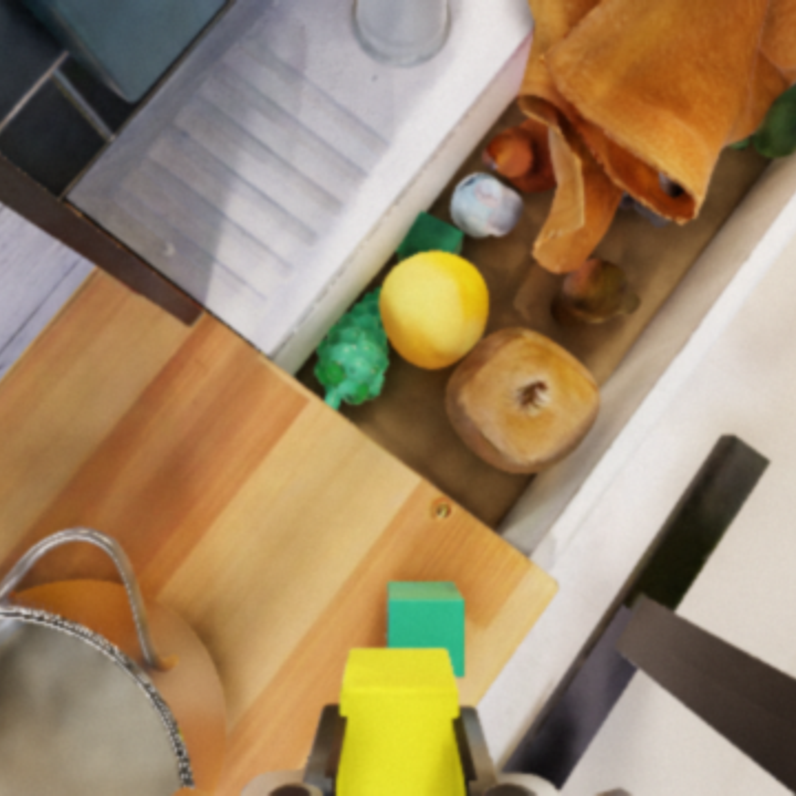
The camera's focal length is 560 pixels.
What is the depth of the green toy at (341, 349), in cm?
32.8
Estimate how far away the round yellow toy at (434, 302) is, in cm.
29.7
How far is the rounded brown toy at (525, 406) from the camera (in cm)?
28.4
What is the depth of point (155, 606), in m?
0.224
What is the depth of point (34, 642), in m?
0.235
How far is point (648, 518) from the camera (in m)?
0.825
